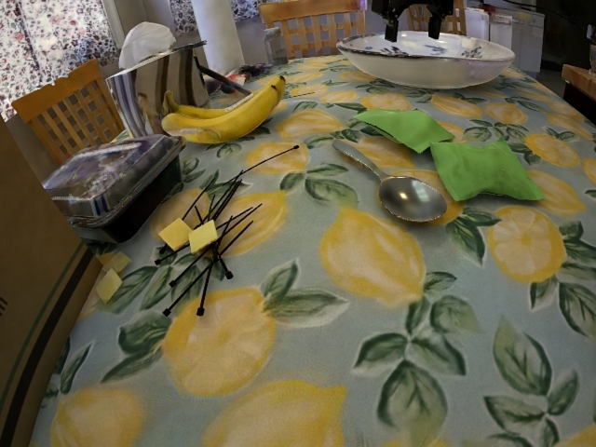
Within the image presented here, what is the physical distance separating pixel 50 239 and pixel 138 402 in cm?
14.1

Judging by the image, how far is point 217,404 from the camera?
0.443 feet

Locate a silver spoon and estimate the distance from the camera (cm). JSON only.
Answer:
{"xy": [411, 196], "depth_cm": 22.9}

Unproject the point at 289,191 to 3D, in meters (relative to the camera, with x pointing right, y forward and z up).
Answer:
(-0.008, 0.266, 0.029)

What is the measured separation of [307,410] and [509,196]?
0.737 ft

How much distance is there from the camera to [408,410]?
11.7 cm

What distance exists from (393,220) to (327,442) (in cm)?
15.9

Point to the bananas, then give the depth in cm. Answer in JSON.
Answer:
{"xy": [245, 114], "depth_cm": 34.8}

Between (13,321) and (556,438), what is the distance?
1.079 feet

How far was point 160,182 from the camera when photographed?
0.275 m

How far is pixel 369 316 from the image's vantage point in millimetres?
163

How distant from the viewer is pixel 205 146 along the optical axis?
379mm

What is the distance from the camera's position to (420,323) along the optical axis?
0.498 ft

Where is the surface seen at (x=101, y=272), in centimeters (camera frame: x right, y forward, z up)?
(-17.8, 22.6, -4.4)

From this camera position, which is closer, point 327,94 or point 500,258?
point 500,258

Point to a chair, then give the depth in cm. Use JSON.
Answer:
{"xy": [34, 109], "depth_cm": 64.9}

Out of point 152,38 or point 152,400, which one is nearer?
point 152,400

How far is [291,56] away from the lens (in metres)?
1.064

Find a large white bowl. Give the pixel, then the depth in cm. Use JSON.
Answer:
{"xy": [440, 58], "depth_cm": 33.0}

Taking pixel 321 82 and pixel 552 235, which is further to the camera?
pixel 321 82

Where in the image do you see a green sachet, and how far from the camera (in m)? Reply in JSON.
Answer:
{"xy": [479, 164], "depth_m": 0.227}

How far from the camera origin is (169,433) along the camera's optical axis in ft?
0.395
